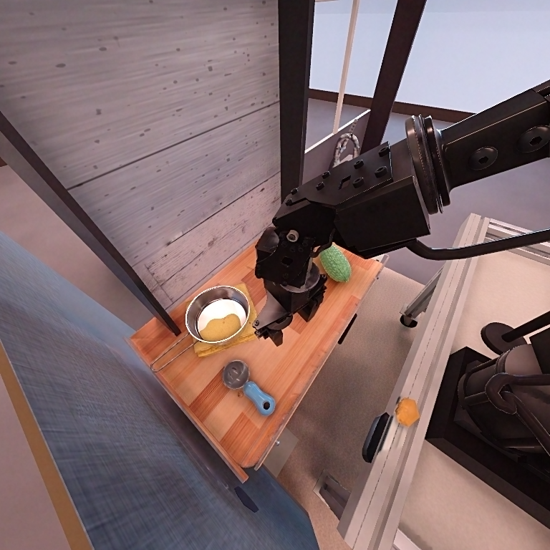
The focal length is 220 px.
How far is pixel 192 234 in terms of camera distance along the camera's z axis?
1.085ft

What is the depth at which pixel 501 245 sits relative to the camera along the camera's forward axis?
98 mm

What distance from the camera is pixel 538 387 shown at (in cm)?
20.5

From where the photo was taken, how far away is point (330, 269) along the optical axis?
0.383m

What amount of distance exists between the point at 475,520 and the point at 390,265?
3.152 ft

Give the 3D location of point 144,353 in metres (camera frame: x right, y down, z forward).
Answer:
(-0.199, 0.119, 0.332)

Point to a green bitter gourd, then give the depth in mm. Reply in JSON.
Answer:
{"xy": [341, 268], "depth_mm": 372}

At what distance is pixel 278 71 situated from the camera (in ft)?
1.019

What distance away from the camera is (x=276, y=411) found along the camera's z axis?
0.918 ft

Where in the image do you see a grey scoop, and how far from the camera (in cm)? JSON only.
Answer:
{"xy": [239, 375], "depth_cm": 30.5}

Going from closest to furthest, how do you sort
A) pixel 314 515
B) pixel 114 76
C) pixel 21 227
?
1. pixel 114 76
2. pixel 314 515
3. pixel 21 227

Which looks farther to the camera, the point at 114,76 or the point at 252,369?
the point at 252,369

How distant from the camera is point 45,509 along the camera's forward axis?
1.958 feet

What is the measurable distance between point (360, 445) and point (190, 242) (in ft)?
2.482

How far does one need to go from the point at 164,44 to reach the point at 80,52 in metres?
0.072

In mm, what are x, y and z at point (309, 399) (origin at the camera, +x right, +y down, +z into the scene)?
(115, 422, 736)

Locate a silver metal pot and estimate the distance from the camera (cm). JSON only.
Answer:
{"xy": [207, 306], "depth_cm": 37.2}

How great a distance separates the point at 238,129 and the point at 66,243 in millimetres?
1510

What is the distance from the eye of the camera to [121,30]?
0.576ft

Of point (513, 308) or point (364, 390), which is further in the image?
point (364, 390)
